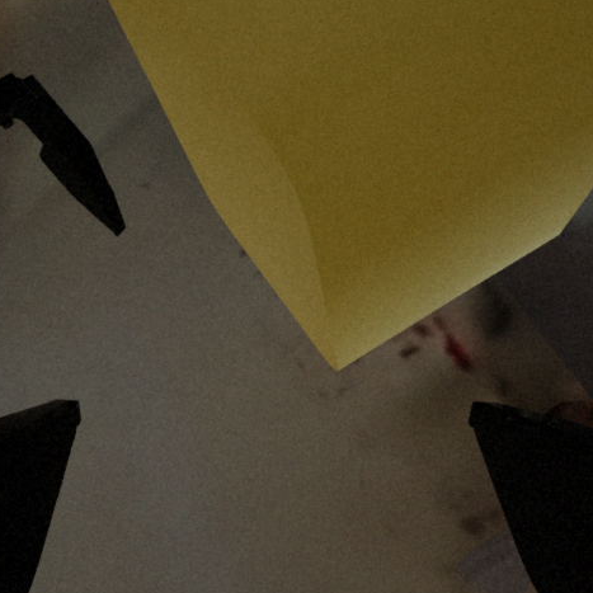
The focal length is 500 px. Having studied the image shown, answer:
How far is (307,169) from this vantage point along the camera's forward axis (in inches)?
4.40

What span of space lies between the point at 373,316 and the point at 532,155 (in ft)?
0.261

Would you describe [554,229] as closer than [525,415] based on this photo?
No

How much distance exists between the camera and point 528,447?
90 millimetres

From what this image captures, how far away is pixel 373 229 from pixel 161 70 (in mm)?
96

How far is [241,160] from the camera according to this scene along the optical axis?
0.474ft

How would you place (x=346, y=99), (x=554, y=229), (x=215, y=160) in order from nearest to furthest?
1. (x=346, y=99)
2. (x=215, y=160)
3. (x=554, y=229)

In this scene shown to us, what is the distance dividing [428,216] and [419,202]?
1.2 centimetres

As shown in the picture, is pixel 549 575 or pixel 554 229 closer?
pixel 549 575

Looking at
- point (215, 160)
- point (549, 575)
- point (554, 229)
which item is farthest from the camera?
point (554, 229)

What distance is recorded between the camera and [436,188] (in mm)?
143

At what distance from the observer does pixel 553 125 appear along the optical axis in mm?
150

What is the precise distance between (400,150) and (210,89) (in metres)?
0.050

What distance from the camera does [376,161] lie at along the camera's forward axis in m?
0.118

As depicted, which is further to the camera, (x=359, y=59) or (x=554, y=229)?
(x=554, y=229)

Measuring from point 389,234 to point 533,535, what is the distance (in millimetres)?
86

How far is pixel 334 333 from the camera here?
0.196 metres

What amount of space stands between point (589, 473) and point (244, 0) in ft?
0.392

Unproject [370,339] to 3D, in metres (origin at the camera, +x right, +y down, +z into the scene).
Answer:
(0.032, 0.019, 0.229)

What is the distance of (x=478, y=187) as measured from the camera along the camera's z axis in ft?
0.517

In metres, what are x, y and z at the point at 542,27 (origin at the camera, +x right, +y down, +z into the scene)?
(0.054, -0.060, 0.116)

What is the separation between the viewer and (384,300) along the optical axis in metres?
0.196

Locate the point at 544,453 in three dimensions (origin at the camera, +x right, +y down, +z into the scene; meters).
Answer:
(0.039, 0.025, 0.086)
